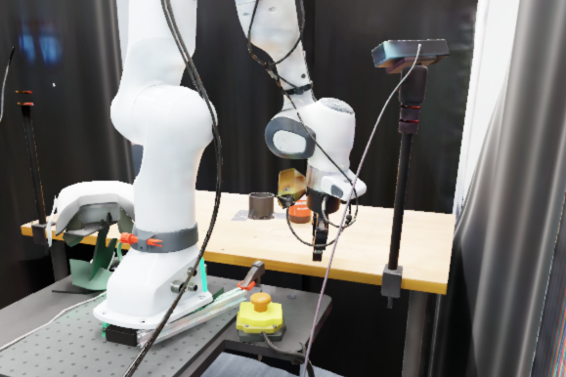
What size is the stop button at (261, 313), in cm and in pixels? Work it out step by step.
Physical size ≈ 8.8 cm
Edges: (261, 293), (261, 341)
Size in pixels = 341 − 293 = 48 px
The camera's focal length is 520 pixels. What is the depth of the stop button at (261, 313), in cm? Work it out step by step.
Depth = focal length × physical size ÷ size in pixels = 520 × 8.8 ÷ 48 = 95.3 cm
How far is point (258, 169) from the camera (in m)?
2.14
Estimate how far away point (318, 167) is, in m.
1.06
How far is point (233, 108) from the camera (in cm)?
209.4
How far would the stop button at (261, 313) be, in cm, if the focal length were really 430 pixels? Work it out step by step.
Depth = focal length × physical size ÷ size in pixels = 430 × 8.8 ÷ 48 = 78.8 cm
